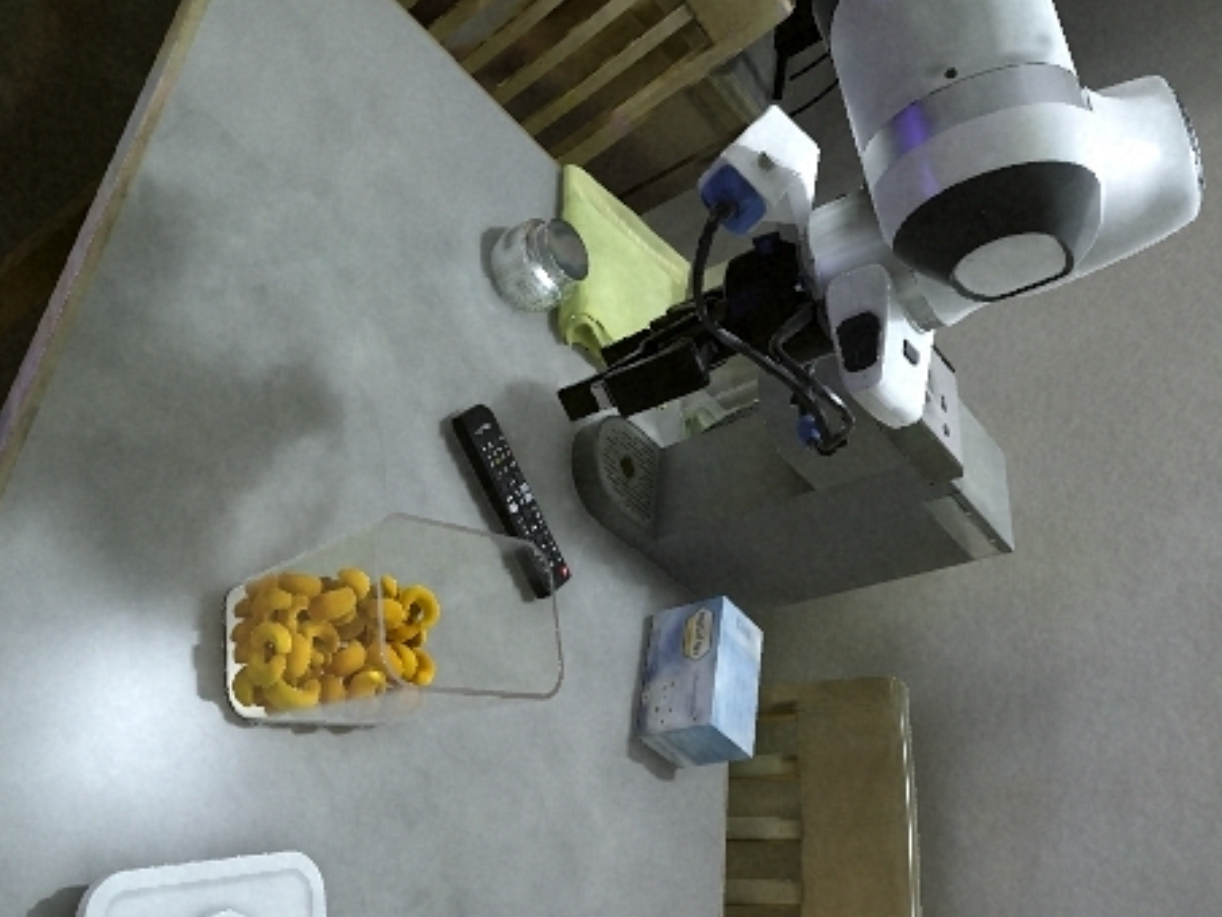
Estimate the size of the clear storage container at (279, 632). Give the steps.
Real span ≈ 21.1 cm
Edge pixels: (223, 637), (555, 600)
Span in pixels = sqrt((555 - 223)^2 + (637 - 600)^2) = 334 px
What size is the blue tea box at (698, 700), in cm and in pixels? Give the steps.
Real span ≈ 14.7 cm
Edge pixels: (693, 765), (706, 601)
Span in pixels = sqrt((706 - 693)^2 + (765 - 601)^2) = 165 px
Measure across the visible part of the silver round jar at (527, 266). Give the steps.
Real span ≈ 8.1 cm
Edge pixels: (508, 229), (550, 309)
Span in pixels = sqrt((550 - 508)^2 + (309 - 229)^2) = 90 px
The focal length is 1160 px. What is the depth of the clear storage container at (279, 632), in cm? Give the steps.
Depth = focal length * real span / span in pixels = 1160 * 21.1 / 334 = 73.3 cm
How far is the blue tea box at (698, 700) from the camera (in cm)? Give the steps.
Depth = focal length * real span / span in pixels = 1160 * 14.7 / 165 = 103.3 cm
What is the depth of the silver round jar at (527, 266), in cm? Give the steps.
Depth = focal length * real span / span in pixels = 1160 * 8.1 / 90 = 104.4 cm
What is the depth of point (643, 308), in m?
1.19
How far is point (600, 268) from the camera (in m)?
1.13
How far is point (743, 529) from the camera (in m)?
1.05
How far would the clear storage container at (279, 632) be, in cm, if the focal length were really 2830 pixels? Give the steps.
Depth = focal length * real span / span in pixels = 2830 * 21.1 / 334 = 178.8 cm
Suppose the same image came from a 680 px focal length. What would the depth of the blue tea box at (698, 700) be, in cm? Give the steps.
Depth = focal length * real span / span in pixels = 680 * 14.7 / 165 = 60.6 cm
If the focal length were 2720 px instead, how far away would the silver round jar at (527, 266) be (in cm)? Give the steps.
Depth = focal length * real span / span in pixels = 2720 * 8.1 / 90 = 244.8 cm
